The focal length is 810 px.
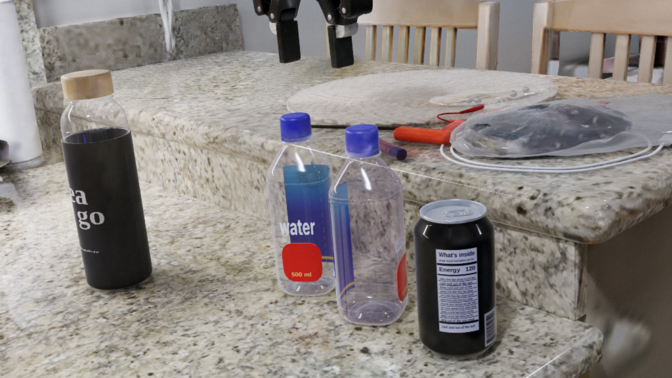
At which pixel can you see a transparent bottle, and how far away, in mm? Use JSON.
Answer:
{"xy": [367, 295], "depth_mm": 732}

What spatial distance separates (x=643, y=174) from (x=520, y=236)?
124 mm

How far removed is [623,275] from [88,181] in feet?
1.761

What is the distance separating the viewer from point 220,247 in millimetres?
975

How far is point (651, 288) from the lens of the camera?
2.670 ft

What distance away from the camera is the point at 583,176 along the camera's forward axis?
744 millimetres

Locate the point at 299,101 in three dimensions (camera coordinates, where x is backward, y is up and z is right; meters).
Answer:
(-1.169, 0.126, -0.052)

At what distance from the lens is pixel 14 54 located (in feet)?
4.478

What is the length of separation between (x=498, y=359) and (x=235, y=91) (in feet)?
2.531

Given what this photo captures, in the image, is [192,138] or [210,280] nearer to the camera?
[210,280]

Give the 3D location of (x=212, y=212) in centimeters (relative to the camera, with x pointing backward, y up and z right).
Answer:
(-110.5, -3.2, -16.8)

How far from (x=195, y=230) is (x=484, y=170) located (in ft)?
1.359

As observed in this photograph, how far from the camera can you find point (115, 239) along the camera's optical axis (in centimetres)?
85.4

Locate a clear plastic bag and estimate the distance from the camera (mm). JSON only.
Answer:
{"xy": [613, 130], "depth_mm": 803}

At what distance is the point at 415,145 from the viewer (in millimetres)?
900

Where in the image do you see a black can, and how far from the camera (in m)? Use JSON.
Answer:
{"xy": [452, 264], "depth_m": 0.643}

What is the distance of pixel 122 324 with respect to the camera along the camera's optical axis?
31.18 inches

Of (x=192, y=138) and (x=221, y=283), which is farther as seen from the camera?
(x=192, y=138)

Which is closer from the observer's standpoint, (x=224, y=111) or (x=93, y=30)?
(x=224, y=111)

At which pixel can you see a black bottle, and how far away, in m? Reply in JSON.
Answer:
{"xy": [90, 161], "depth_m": 0.826}

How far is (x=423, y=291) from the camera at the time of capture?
0.668 meters
